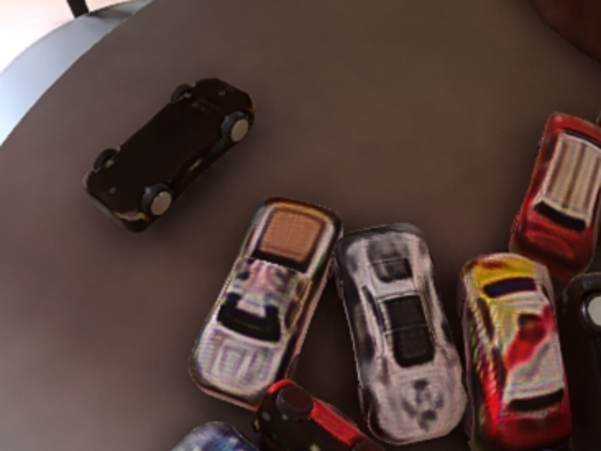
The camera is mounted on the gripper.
### Tell me if the white car at x=412, y=348 is wider than 50 millimeters.
no

### Camera-wise, the overturned black toy car at x=138, y=164 or the tiny red toy car at x=296, y=414, which is closer?
the tiny red toy car

